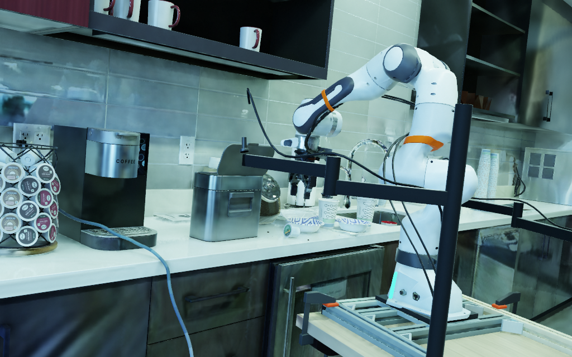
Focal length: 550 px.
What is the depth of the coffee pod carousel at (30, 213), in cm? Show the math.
Physical size: about 27.7 cm
Edge pixels: (30, 144), (30, 255)
Size in pixels = 255 - 144 = 111 px
Distance = focal length * physical size / size in pixels = 550 * 27.7 / 111 = 137.3 cm
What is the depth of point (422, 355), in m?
1.122
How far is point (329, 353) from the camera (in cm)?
137.7
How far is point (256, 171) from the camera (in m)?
1.837
